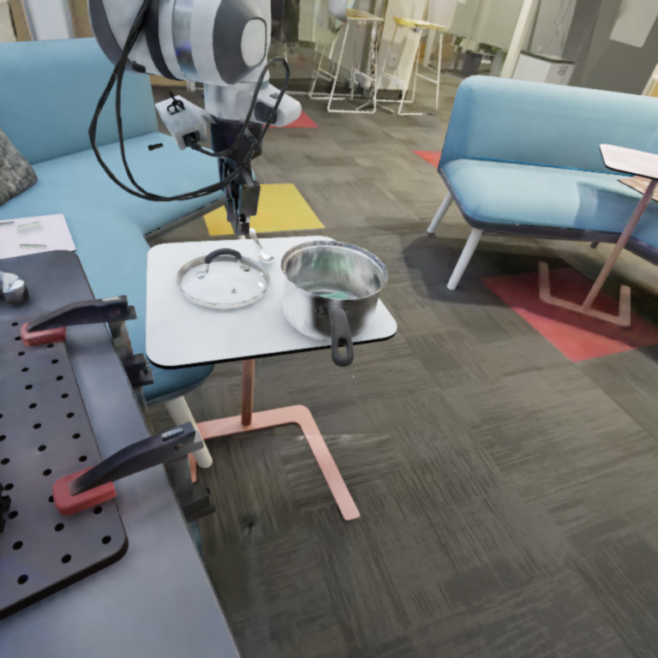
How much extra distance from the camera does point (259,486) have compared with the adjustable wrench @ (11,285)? 68.8 centimetres
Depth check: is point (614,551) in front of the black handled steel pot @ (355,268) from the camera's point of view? No
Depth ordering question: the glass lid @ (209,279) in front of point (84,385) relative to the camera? No
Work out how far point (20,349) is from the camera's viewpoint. 44.4 centimetres
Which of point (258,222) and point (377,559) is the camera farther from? Point (258,222)
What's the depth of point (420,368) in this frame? 162.9 centimetres
